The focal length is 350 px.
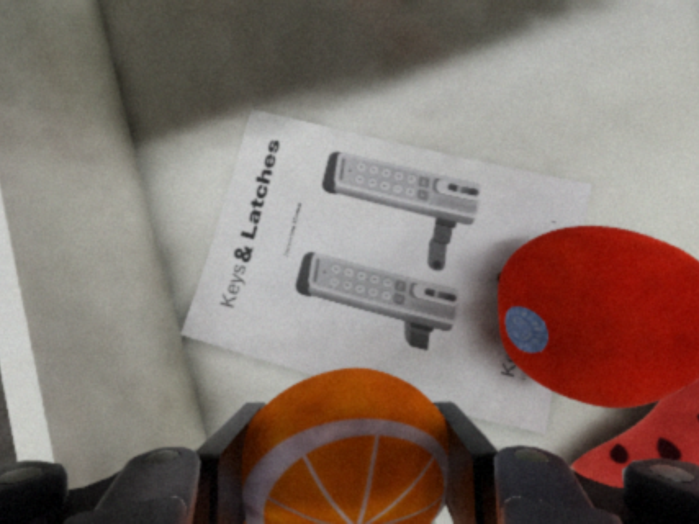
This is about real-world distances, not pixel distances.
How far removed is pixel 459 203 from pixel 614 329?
10.5 centimetres

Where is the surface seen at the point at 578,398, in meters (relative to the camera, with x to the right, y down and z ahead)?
(0.098, 0.058, 0.149)

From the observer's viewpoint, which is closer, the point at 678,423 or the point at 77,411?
the point at 77,411

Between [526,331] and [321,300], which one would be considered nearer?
[526,331]

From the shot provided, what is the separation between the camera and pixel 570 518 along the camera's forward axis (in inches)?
1.40

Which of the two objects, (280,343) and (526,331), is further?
(280,343)

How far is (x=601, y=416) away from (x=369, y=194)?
0.183 m

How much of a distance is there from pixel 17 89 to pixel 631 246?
262 millimetres

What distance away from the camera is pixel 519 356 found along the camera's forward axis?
0.162 m

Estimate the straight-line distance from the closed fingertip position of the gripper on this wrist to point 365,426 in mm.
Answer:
33

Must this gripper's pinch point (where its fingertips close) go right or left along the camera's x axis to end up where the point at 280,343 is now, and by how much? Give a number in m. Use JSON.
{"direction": "left", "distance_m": 0.039}

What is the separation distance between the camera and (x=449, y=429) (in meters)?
0.083

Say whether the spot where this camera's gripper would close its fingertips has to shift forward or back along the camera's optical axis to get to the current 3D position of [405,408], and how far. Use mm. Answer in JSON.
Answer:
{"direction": "back", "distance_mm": 25}

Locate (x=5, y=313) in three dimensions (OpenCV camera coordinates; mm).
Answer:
(-123, 18, 128)

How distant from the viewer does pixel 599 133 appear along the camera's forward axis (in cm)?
21.0

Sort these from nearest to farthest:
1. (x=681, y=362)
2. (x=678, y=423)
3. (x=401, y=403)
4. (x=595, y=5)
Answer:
(x=401, y=403) → (x=681, y=362) → (x=678, y=423) → (x=595, y=5)

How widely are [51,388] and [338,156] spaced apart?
0.174m

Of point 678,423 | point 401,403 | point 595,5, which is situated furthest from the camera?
point 595,5

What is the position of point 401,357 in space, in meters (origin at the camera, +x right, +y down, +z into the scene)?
(0.030, 0.054, 0.198)

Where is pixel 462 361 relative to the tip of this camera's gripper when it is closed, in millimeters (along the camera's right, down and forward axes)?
(63, 4, 92)

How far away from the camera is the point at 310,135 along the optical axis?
22.0 centimetres

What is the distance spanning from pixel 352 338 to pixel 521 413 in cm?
10.1

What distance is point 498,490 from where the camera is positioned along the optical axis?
0.050m

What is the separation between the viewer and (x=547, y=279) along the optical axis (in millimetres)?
145

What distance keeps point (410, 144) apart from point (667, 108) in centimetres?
15.4

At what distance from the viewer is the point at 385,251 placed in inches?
8.26

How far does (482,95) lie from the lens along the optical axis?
0.712ft
